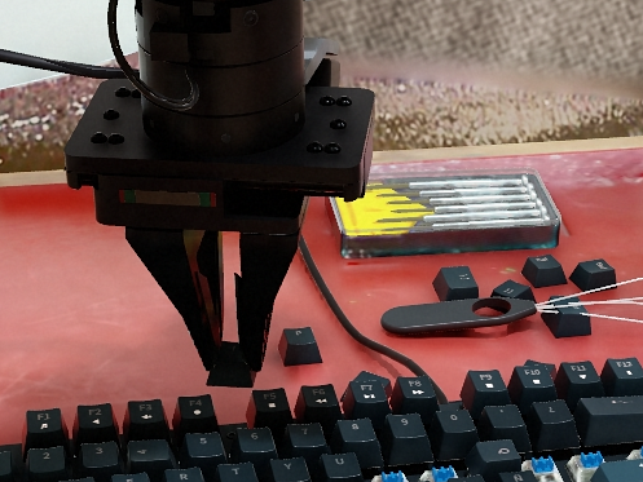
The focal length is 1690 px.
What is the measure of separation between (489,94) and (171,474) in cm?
46.2

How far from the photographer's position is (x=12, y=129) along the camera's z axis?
3.189 ft

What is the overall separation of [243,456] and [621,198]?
376mm

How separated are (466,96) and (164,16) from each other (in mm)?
483

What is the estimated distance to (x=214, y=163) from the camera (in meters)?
0.566

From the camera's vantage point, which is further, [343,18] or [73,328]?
[343,18]

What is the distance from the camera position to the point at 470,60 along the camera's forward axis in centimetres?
100.2

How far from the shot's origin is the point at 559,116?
3.376ft

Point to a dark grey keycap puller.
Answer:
(437, 315)

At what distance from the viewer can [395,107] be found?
3.306ft

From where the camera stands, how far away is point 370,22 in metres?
0.982

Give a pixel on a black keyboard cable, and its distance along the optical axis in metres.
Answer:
(441, 399), 0.704 metres

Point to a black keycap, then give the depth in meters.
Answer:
[304, 344], 0.762 meters

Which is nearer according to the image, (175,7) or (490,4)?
(175,7)

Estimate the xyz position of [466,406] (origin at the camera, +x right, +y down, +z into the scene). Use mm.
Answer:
(58, 66, 672)

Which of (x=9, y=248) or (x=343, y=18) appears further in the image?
(x=343, y=18)

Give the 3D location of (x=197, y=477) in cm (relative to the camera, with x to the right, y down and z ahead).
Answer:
(-4.5, 8.6, 61.4)

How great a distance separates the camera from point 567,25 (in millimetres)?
1003

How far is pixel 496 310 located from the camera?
31.98 inches

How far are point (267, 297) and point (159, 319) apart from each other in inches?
8.27
